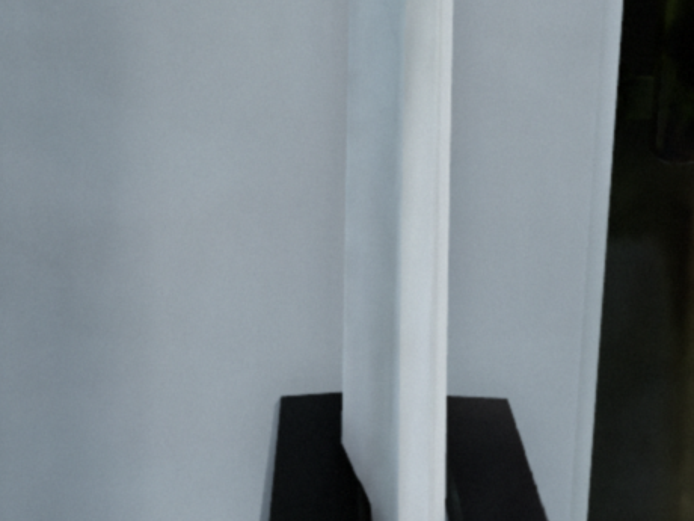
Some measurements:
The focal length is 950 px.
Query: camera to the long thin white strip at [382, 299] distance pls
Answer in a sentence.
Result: It's roughly 5.8 cm from the lens.
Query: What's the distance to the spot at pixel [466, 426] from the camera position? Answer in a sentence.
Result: It's roughly 7.1 cm from the lens.
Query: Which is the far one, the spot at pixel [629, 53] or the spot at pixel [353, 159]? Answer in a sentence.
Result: It's the spot at pixel [629, 53].
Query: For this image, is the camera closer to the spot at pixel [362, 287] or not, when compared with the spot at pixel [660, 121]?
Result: Yes
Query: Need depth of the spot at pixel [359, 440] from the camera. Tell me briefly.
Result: Looks like 6.4 cm.
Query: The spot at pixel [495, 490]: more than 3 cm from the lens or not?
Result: Yes
